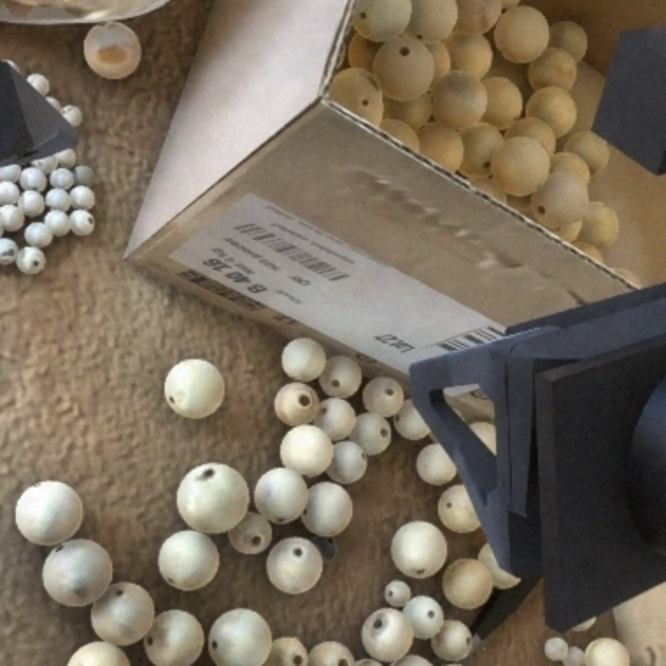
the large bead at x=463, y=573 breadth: 2.4 cm
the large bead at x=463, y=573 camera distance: 50.2 cm
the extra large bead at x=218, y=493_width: 2.9 cm
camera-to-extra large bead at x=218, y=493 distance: 42.6 cm
